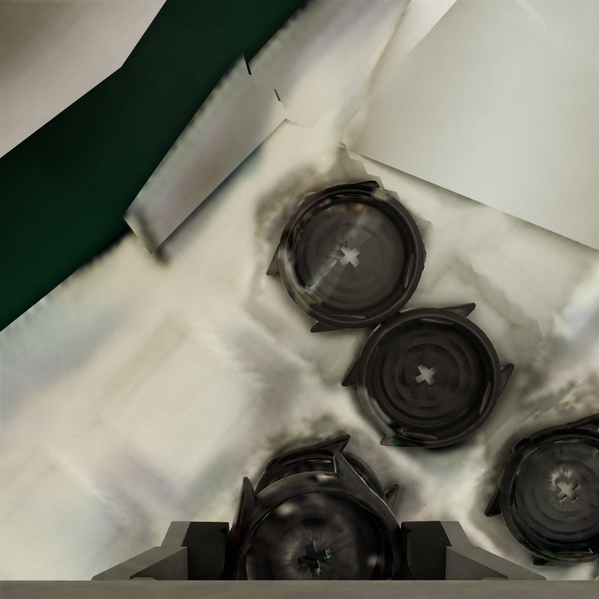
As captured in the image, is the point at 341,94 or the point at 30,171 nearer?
the point at 341,94

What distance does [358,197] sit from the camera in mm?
221

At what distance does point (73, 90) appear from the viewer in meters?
0.19

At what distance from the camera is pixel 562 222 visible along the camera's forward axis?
0.707ft

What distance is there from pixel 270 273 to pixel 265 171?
0.107ft

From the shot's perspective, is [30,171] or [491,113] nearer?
[491,113]

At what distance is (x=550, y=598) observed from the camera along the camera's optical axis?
124 millimetres

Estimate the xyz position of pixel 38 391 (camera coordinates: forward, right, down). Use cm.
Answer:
(23.9, -8.9, 3.1)

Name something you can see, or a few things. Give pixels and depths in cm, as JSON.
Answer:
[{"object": "black component", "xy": [386, 240], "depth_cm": 22.8}]

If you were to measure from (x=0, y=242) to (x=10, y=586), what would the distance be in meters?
0.15

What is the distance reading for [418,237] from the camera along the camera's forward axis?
220mm

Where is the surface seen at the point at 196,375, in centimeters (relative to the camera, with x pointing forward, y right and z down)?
(24.0, -3.5, 2.6)

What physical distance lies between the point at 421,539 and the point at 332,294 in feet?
0.29

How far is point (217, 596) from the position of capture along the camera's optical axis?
12.4cm

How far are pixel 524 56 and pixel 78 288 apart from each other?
16.0cm

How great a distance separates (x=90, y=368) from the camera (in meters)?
0.23

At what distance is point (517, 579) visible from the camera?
5.77 inches
